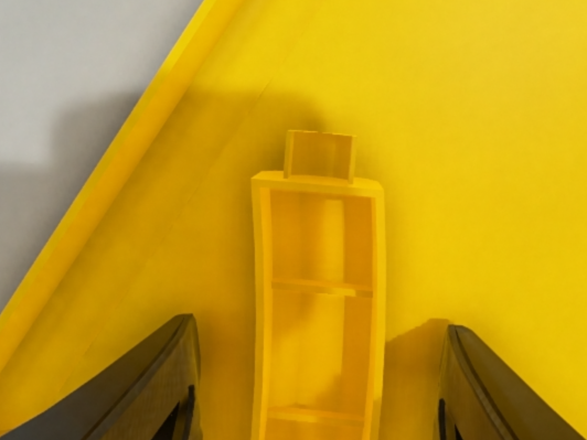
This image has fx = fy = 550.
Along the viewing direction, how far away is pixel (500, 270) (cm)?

9.8 cm

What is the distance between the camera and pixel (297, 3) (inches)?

3.7 in

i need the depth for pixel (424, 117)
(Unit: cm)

9.4 cm

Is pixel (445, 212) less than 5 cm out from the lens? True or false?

false

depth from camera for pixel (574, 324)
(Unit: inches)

3.9 in

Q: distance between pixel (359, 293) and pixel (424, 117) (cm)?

3.3 cm

